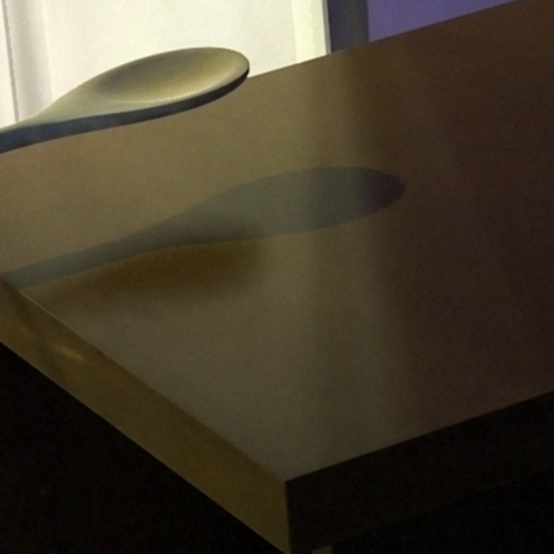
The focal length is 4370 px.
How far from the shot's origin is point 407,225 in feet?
6.119

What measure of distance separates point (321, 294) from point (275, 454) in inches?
5.72

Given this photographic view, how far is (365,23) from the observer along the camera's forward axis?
2.417 meters

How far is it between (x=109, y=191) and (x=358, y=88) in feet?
0.491

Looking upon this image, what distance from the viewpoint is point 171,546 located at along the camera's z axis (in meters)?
2.081

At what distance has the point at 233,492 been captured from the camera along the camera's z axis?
1.700 meters

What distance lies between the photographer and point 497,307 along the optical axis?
1783 millimetres

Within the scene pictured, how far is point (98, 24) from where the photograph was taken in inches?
108.84

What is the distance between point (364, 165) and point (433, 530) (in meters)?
0.271

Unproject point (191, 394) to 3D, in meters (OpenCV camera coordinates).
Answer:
(-0.034, 0.046, 1.731)

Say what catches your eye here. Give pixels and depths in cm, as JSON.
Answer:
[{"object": "spoon", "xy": [193, 87], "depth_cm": 191.5}]

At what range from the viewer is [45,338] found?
1.823 meters

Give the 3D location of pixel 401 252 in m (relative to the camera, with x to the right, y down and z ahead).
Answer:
(0.052, -0.010, 1.840)

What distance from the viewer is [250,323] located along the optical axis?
1.787m

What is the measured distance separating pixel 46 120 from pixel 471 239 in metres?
0.193
